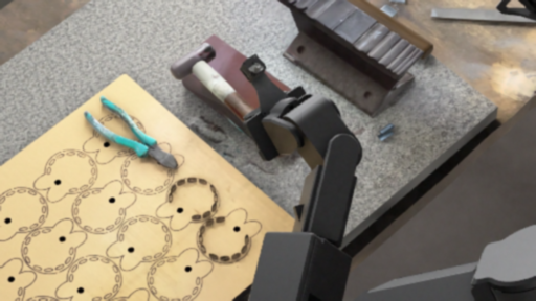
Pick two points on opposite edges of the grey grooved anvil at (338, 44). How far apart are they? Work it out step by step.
True span ~ 21.0 cm
Endpoints: (291, 13), (403, 88)
Apparent span = sqrt((403 - 291)**2 + (88 - 13)**2) = 135 px
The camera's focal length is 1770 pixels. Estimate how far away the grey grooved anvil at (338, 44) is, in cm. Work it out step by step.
Depth = focal length * true span / apparent span = 1770 * 21.0 / 135 = 275.3 cm
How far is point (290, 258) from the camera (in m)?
2.28
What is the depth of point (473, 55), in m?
2.78
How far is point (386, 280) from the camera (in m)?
3.65
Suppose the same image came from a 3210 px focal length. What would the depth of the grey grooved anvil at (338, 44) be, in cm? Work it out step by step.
Depth = focal length * true span / apparent span = 3210 * 21.0 / 135 = 499.3 cm
